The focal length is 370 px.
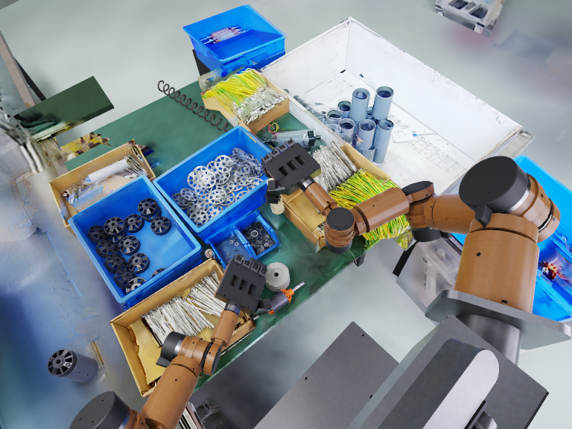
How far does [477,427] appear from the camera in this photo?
1.275ft

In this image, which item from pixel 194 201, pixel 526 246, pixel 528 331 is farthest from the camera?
pixel 194 201

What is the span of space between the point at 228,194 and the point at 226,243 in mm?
215

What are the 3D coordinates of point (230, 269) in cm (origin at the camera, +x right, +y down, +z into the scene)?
(-16.6, 16.6, 109.7)

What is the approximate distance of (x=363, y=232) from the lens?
102.2 cm

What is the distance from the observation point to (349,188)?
135.0cm

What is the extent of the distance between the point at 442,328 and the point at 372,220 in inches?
18.17

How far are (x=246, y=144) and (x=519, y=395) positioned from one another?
1266 millimetres

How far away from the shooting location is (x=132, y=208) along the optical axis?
1424 mm

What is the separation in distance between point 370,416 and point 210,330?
0.728 meters

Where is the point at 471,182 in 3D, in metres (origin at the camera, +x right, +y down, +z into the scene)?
(0.395, -0.067, 0.781)

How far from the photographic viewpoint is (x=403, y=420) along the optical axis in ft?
1.209

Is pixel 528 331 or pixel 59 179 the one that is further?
pixel 59 179

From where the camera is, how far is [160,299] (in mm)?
1204

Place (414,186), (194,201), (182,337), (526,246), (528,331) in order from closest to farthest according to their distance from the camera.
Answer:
1. (528,331)
2. (526,246)
3. (182,337)
4. (414,186)
5. (194,201)

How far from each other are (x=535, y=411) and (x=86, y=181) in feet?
5.210

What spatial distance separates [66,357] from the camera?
1070 millimetres

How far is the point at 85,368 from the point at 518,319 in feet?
3.766

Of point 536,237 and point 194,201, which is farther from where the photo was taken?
point 194,201

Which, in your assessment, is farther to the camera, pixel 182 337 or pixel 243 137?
pixel 243 137

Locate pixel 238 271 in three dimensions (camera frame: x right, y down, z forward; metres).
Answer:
(-0.143, 0.172, 1.108)

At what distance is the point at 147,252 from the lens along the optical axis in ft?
4.446

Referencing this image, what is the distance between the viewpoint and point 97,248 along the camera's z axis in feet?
4.225
